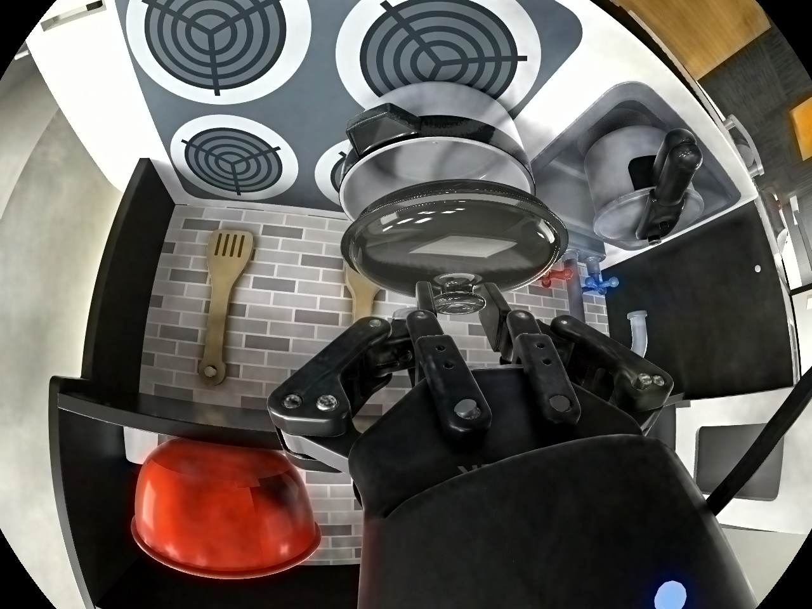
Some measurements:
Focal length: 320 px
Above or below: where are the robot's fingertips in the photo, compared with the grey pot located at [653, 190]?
Below
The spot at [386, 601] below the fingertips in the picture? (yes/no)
Yes
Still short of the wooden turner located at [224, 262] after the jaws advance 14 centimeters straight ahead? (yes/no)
No
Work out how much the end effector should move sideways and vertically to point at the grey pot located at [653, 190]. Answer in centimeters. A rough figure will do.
right: 19; up: 7
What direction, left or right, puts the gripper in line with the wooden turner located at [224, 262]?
left
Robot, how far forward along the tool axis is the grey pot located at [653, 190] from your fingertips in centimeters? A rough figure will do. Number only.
7
